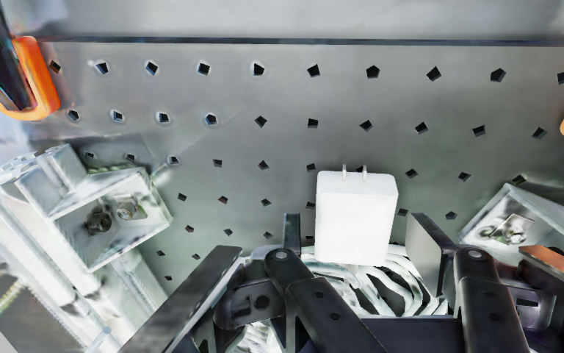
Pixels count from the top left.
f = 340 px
Estimate depth: the white power adapter @ 350,233.
1. 17.3 cm
2. 11.4 cm
1
Kindly provide the distance between the white power adapter @ 350,233 and point 229,20.
1. 8.2 cm
2. 11.7 cm
3. 4.1 cm
4. 5.8 cm
2
What's the straight distance from point 156,45 over to point 370,254?
1. 7.2 cm
2. 14.6 cm
2
Depth reading at point 406,184?
1. 32.9 cm
2. 17.6 cm
3. 5.0 cm
4. 9.4 cm
2
